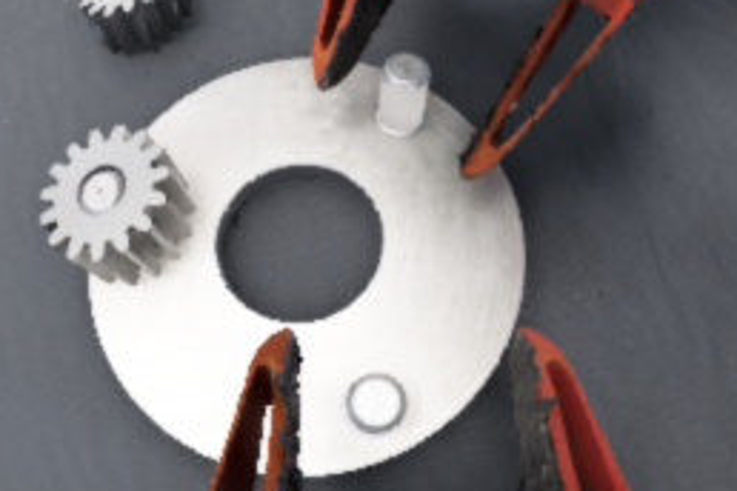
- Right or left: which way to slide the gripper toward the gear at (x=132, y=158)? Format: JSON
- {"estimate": "left"}
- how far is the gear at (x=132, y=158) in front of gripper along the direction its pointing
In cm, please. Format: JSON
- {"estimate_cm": 5.2}
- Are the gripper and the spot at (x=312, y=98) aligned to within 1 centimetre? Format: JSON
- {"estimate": false}
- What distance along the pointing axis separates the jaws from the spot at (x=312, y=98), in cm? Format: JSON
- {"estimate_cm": 9.5}
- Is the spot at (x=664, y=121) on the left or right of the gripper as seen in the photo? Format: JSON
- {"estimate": "right"}
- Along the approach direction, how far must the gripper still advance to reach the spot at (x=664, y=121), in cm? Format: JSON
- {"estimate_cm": 10.3}
